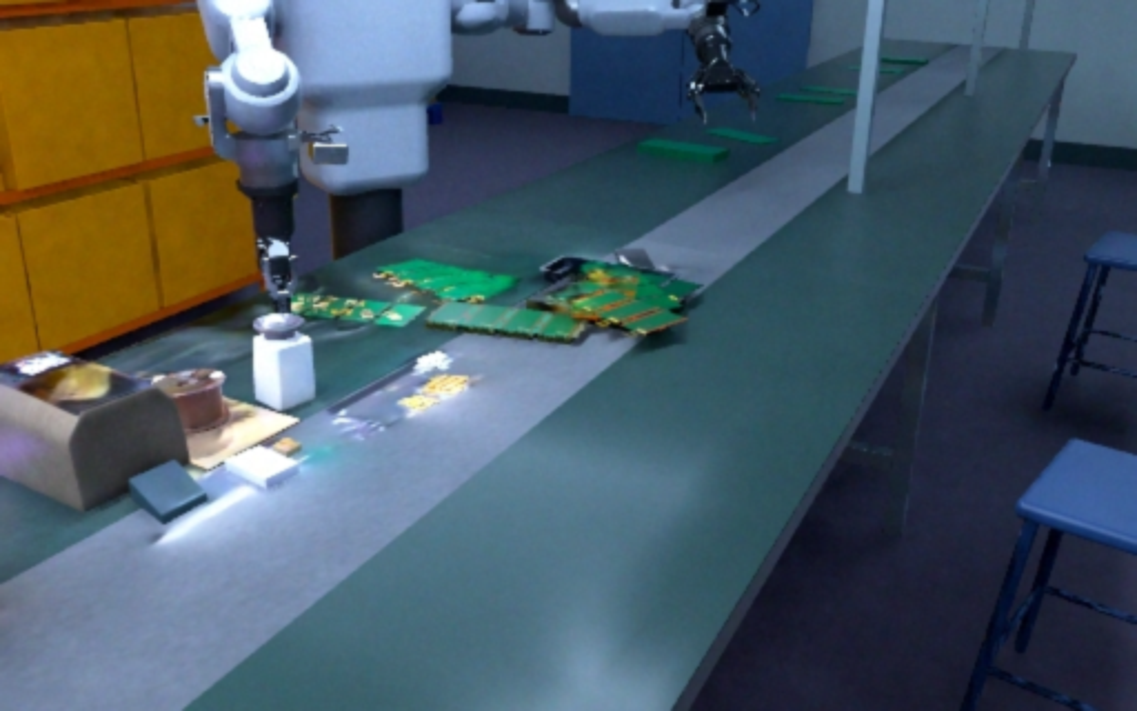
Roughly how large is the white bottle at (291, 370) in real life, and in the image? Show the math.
Actual span ≈ 6.4 cm
Edges: (253, 373), (312, 369)
Span in the image = √((312 - 253)² + (373 - 369)²) = 59 px
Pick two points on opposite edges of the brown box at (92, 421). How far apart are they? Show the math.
Actual span ≈ 13.1 cm
Edges: (65, 504), (110, 369)
Span in the image = √((110 - 65)² + (504 - 369)²) = 142 px
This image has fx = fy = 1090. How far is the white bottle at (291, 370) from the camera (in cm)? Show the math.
Distance from the camera = focal length · actual span / span in the image = 1090 · 6.4 / 59 = 118.2 cm
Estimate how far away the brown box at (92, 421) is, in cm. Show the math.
Distance from the camera = focal length · actual span / span in the image = 1090 · 13.1 / 142 = 100.6 cm
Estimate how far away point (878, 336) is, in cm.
143.0
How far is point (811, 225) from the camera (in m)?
1.95
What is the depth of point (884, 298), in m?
1.57
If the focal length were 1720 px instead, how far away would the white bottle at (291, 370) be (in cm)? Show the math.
Distance from the camera = focal length · actual span / span in the image = 1720 · 6.4 / 59 = 186.6 cm
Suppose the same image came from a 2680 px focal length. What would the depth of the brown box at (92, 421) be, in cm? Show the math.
Distance from the camera = focal length · actual span / span in the image = 2680 · 13.1 / 142 = 247.2 cm
